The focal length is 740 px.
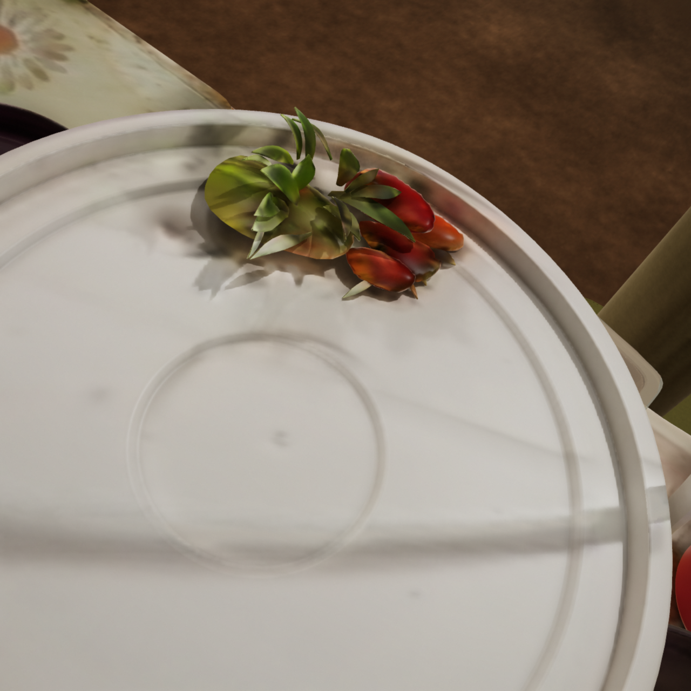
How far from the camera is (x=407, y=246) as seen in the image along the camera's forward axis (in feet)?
0.625

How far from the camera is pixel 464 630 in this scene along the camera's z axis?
5.82 inches

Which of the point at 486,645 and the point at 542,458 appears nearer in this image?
the point at 486,645

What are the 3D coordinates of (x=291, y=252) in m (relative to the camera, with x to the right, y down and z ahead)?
(-0.014, -0.023, 0.187)

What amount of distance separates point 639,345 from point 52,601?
2.831 feet

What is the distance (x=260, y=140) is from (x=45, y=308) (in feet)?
0.238

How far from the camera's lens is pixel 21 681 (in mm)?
127

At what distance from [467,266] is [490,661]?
0.096 m

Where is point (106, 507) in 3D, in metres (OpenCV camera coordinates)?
(-0.047, 0.032, 0.146)

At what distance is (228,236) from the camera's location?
0.610 ft

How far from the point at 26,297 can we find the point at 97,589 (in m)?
0.068

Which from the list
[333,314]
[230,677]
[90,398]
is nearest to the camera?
[230,677]

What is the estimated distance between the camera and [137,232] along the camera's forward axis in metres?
0.181

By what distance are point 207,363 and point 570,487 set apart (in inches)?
3.45

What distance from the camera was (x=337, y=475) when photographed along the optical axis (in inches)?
6.33

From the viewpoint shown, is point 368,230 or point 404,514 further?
point 368,230

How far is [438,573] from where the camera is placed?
0.153 meters

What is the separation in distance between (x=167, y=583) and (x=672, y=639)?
0.665 ft

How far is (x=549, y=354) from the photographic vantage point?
0.186 metres

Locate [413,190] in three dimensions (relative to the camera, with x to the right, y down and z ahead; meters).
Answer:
(0.017, -0.040, 0.190)

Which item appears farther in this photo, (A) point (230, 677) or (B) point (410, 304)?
(B) point (410, 304)

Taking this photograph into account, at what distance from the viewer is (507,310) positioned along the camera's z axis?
19.0 centimetres

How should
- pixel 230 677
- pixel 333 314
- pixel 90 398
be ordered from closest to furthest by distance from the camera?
pixel 230 677 → pixel 90 398 → pixel 333 314
